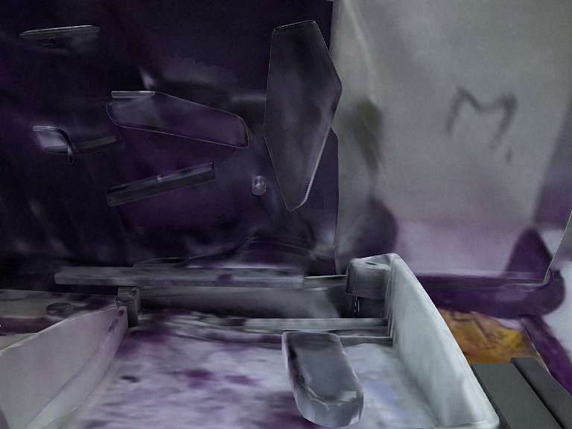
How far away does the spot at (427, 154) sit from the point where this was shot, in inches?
approximately 6.8 in
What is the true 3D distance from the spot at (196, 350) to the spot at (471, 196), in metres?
approximately 0.103 m
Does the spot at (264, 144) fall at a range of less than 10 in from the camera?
yes
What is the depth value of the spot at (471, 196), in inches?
approximately 7.1 in
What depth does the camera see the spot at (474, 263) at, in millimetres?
approximately 188 mm
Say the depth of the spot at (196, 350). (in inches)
approximately 5.3 in
